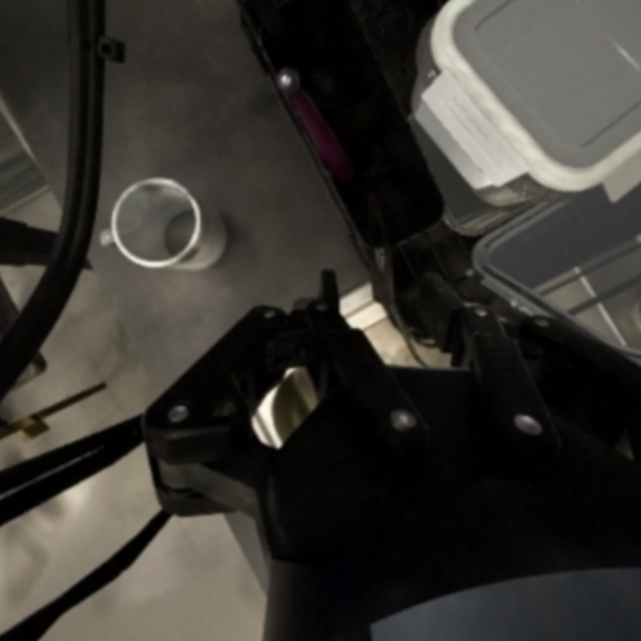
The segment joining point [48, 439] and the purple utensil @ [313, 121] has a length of 155.6 centimetres.
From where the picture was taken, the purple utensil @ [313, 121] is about 16.5 centimetres away.
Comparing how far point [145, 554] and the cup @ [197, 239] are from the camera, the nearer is the cup @ [197, 239].
